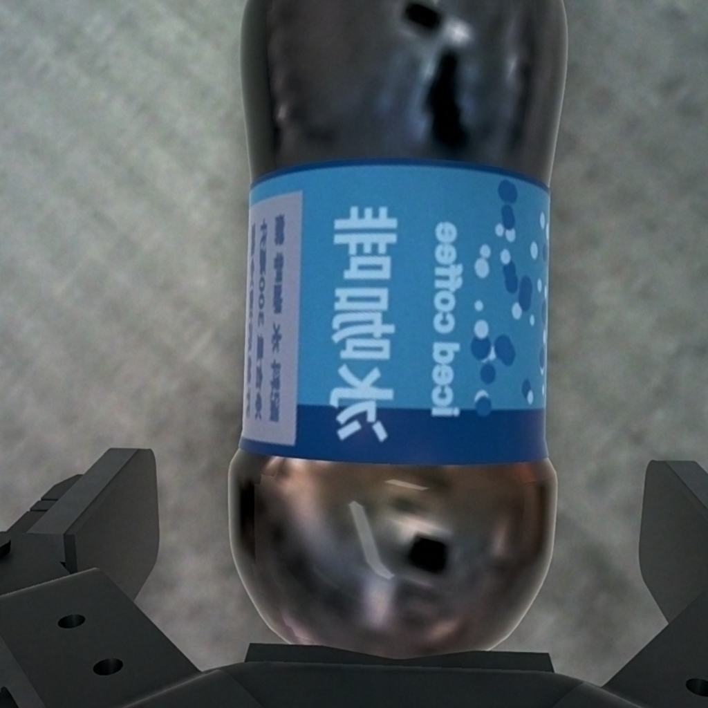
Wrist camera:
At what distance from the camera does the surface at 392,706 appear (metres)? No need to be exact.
approx. 0.08 m
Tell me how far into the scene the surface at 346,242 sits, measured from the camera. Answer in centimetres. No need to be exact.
approx. 12 cm
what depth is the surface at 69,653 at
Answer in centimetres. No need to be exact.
approx. 7 cm
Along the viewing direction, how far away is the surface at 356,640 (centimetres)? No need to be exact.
approx. 12 cm
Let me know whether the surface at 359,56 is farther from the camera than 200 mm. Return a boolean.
false
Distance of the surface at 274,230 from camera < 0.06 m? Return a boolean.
false
